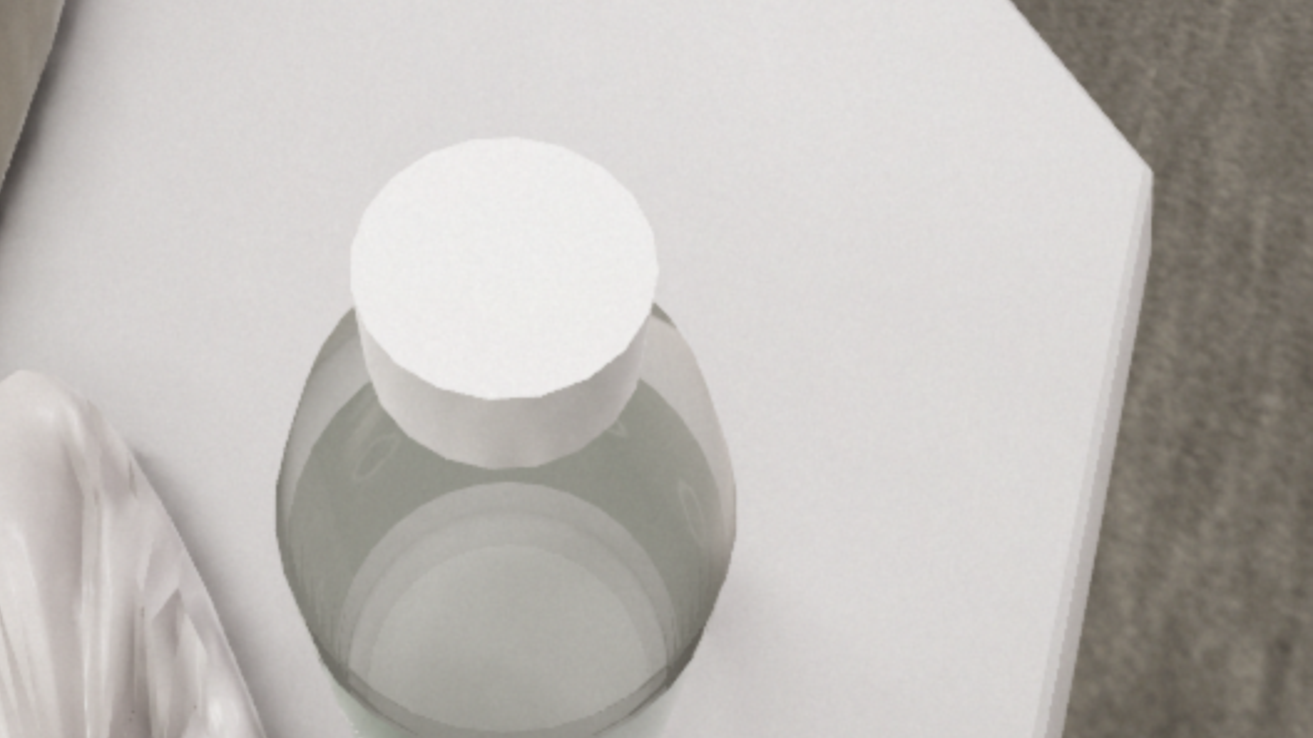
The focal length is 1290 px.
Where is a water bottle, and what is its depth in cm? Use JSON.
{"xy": [553, 398], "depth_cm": 11.8}
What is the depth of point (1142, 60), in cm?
108.5
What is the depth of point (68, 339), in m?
0.299
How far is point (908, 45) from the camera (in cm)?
35.0
